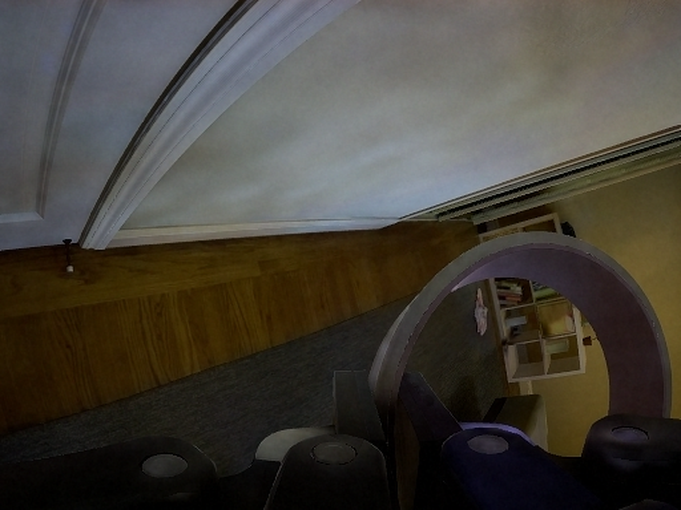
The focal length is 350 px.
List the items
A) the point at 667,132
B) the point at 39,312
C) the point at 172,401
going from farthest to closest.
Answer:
the point at 667,132
the point at 172,401
the point at 39,312

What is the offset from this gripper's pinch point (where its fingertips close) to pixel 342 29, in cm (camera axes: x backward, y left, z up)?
(-21.7, 0.7, 25.8)

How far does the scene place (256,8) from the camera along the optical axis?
234 millimetres

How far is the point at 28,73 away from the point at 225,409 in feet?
3.148

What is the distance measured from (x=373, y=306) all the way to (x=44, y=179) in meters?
1.388

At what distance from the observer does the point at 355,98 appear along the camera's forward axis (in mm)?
449

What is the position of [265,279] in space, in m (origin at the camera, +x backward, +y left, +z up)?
(-1.175, 0.255, -0.083)

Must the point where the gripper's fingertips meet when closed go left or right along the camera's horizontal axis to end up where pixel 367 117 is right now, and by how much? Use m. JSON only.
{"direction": "right", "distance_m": 0.033}

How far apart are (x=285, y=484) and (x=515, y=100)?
2.217ft

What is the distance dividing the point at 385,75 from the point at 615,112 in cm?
71.7

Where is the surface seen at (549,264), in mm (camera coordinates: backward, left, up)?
(-84, -57, -3)

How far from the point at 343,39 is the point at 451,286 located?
0.331 m

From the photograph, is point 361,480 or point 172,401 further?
point 172,401

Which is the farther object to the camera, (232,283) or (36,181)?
(232,283)

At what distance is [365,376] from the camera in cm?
7.4

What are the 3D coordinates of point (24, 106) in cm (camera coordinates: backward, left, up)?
(-23.2, 32.0, 15.0)

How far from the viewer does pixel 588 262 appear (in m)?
0.075

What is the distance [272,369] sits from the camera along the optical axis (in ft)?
3.588

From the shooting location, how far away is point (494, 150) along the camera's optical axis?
85.4cm

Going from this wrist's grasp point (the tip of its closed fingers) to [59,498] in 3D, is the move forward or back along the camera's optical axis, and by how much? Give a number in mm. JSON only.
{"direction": "back", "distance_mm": 61}

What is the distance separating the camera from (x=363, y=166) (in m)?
0.765

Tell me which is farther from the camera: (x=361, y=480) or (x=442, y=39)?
(x=442, y=39)

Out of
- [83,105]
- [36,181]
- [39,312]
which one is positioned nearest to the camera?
[83,105]

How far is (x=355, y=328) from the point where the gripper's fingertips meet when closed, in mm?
1406

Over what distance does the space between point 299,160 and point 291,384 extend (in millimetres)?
803

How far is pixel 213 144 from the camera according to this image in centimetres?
47.0

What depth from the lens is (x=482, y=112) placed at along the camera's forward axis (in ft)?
1.894
